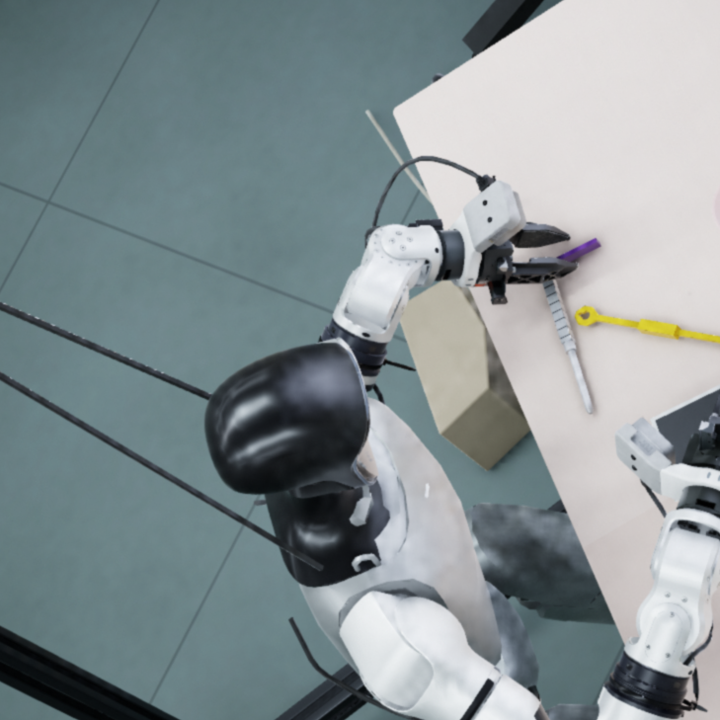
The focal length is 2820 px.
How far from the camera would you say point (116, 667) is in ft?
12.494

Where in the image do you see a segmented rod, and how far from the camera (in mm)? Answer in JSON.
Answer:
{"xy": [568, 335], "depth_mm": 2722}

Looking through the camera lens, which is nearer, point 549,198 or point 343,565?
point 343,565

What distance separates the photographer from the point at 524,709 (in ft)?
7.638

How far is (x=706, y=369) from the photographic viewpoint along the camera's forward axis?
264.8cm

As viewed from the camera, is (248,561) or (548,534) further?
(248,561)

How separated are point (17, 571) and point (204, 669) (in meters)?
0.367

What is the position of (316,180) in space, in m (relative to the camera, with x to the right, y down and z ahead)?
(-0.061, -0.253, 3.964)

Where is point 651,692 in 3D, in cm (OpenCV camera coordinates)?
(23.8, 27.2, 230.0)

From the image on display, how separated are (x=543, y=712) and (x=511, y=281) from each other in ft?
1.728

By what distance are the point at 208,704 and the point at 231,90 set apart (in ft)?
3.059

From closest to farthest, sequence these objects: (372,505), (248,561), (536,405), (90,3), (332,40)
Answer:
(372,505)
(536,405)
(248,561)
(332,40)
(90,3)

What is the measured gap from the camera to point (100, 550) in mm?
3897

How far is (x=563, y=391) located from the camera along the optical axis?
271.4 centimetres

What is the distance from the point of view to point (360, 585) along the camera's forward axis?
2.364 m

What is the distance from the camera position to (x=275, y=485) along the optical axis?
226.2 centimetres

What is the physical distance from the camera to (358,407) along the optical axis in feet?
7.375

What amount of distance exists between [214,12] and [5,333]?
56.7 centimetres

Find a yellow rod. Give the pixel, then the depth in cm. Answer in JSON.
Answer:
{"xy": [645, 329], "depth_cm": 268.3}
